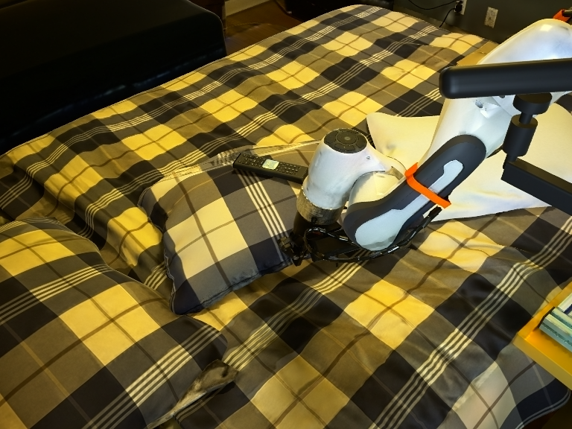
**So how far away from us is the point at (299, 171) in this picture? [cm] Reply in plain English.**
It's roughly 118.5 cm from the lens.

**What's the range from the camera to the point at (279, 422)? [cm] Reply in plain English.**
I'd say 96.0 cm.

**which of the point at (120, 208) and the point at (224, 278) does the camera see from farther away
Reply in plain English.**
That would be the point at (120, 208).

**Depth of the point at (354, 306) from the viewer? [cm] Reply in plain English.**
Around 112.5 cm.

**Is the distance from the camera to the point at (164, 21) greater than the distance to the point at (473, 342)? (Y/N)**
Y

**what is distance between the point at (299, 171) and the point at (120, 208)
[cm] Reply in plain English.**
Best guess: 50.8 cm.

